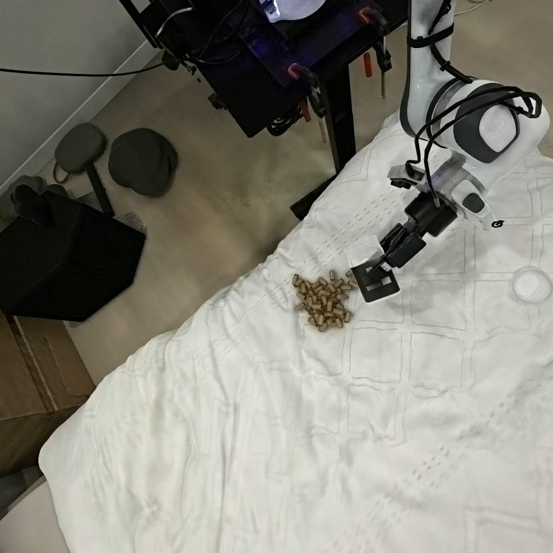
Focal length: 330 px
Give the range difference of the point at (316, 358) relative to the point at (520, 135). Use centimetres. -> approx. 24 cm
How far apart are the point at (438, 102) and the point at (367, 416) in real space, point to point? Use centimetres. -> approx. 57 cm
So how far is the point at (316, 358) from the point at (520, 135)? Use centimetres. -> approx. 53 cm
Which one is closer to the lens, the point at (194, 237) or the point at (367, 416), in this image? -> the point at (367, 416)
